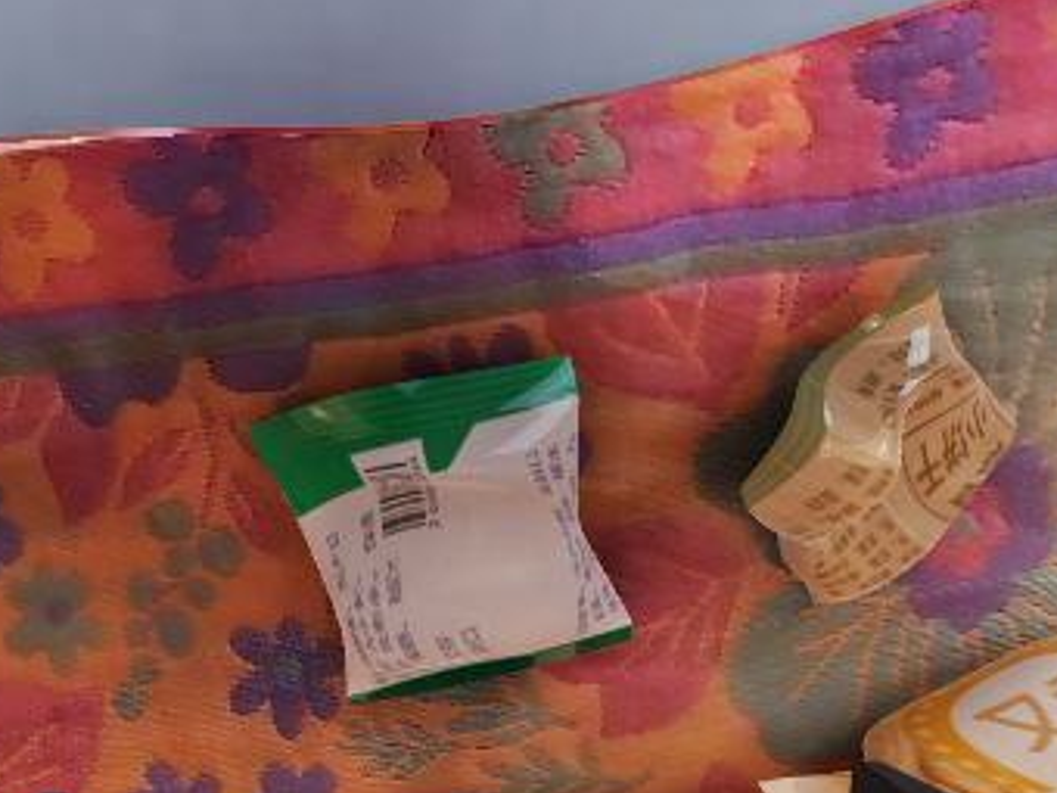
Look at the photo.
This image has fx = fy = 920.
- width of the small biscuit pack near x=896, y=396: 5.1 centimeters
